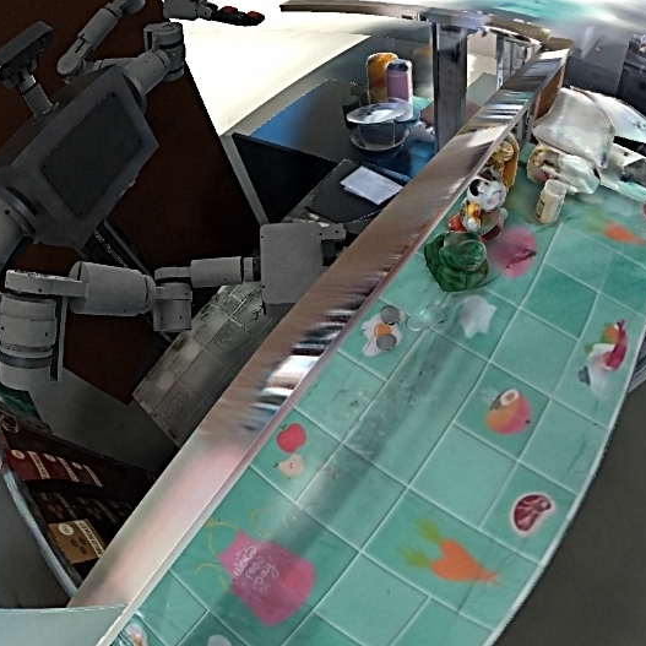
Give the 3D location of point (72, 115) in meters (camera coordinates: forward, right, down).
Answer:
(0.590, -0.501, -0.384)

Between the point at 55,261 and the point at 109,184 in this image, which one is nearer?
the point at 109,184

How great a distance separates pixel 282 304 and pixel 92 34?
972 mm

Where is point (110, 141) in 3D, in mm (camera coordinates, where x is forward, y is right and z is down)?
(695, -461, -369)

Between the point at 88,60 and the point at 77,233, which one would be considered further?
the point at 88,60

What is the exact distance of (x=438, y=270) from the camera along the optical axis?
21.41 inches

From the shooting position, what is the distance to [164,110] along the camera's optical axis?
1286 mm

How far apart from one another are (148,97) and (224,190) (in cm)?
60.9

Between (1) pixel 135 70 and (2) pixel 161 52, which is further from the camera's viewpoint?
(2) pixel 161 52

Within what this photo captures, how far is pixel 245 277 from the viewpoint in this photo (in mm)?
663

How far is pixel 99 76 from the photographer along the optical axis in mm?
610

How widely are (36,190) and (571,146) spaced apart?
0.942 meters

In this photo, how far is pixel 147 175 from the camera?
1.387m

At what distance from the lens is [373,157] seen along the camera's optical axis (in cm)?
130.6

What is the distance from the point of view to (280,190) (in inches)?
67.04

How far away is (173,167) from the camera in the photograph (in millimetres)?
1460

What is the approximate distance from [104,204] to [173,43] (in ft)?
1.511
